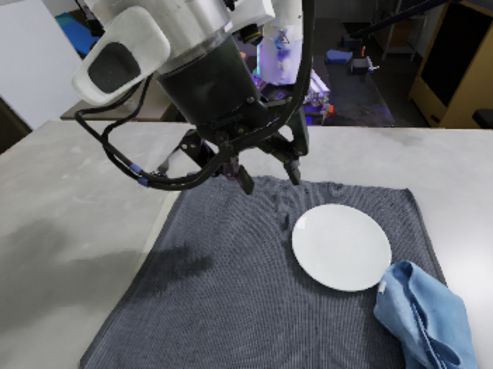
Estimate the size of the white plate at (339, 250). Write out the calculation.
Physical size ≈ 13.9 cm
Edges: (292, 247), (390, 247)
Size in the image = 390 - 292 = 98 px
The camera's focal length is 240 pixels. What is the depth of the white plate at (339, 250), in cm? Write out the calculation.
Depth = focal length * physical size / size in the image = 240 * 13.9 / 98 = 34.0 cm
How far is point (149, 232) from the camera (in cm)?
39.5
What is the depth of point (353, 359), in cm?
26.6
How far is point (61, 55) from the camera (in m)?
1.507
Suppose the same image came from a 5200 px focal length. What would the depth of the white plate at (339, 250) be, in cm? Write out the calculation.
Depth = focal length * physical size / size in the image = 5200 * 13.9 / 98 = 737.6 cm
